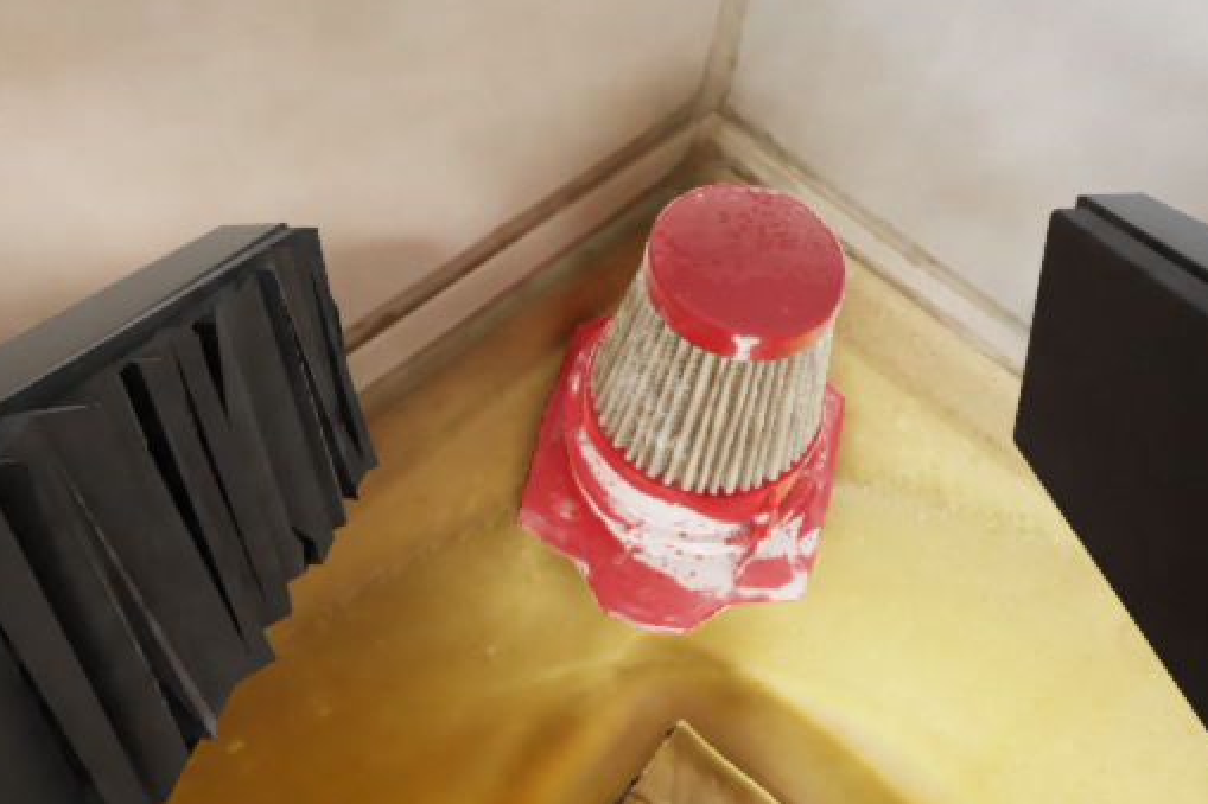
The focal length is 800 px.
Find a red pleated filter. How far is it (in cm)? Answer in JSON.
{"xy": [634, 463], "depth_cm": 21.9}
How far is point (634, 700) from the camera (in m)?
0.332
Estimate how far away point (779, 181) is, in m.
0.300
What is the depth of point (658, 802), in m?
0.284
